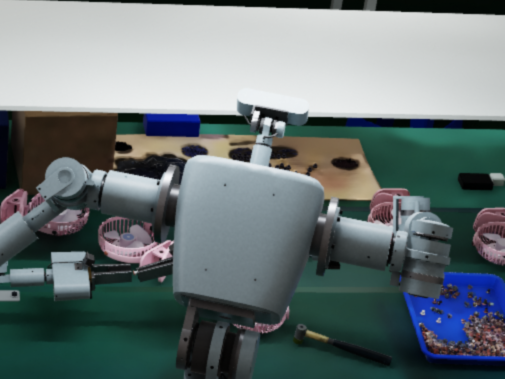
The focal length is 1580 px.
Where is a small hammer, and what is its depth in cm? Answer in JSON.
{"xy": [299, 337], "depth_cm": 382.6}
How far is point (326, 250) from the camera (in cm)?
321.3
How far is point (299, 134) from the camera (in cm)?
473.0
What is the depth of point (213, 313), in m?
3.245
